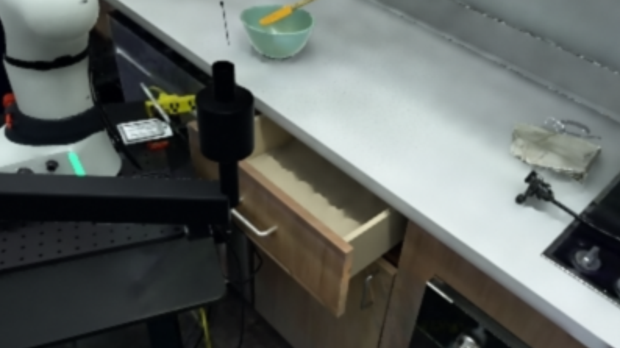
The distance between the camera and the beige folded cloth located at (536, 150) comes out to 0.996 meters.
The range from the camera to point (297, 184) is 1.158 meters.
The distance between the lens and point (194, 217) is 0.351 meters.
The camera is separated from point (374, 77) by 1.219 meters.
The direct distance between the beige folded cloth located at (536, 150) and point (194, 217) works out to 0.832 meters.
